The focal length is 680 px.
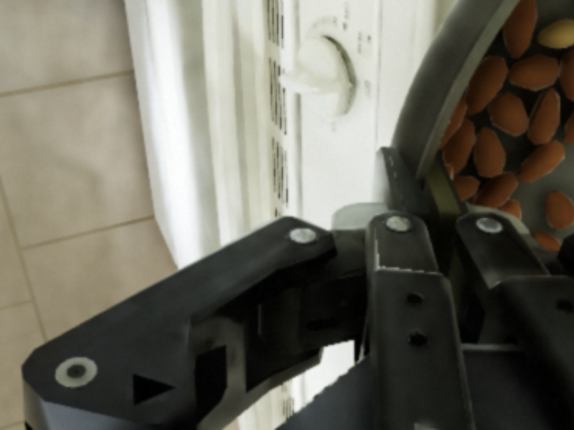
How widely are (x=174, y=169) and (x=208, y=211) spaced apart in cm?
19.2

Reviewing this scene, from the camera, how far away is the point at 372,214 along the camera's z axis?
13.9cm

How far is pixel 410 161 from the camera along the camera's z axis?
15.1 centimetres

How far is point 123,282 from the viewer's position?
1433 millimetres

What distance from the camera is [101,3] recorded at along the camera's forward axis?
1151 millimetres

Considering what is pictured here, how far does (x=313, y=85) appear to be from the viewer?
1.274ft

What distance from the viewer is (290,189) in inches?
20.20

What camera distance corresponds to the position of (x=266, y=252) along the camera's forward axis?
0.12 metres

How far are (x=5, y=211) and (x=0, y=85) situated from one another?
0.791ft

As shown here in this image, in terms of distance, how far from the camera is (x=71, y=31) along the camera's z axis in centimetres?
115.5

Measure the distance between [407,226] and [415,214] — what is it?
0.42 inches

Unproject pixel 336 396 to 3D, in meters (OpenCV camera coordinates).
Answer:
(0.007, 0.024, 0.091)

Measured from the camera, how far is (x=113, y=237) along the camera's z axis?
1.37 metres

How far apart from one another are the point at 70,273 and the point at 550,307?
1.37m

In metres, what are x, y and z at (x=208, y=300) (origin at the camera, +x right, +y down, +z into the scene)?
(-0.012, 0.013, 0.101)

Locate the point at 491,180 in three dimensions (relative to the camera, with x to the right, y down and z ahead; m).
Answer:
(0.062, -0.011, 0.206)
